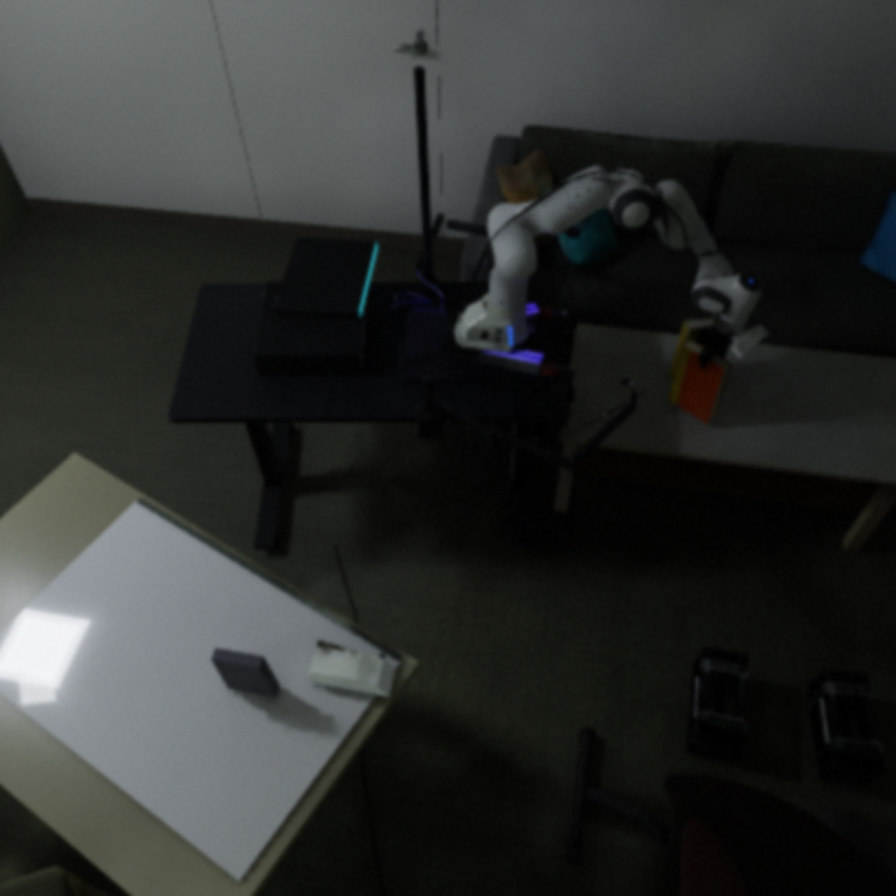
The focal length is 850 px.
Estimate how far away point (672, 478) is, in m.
3.027
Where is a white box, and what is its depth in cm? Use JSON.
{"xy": [375, 676], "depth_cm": 196.4}
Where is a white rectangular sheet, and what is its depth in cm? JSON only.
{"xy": [113, 676], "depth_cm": 205.2}
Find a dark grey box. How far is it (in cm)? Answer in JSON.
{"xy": [252, 665], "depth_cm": 187.7}
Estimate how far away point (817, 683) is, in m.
2.639
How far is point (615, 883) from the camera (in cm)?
244.3
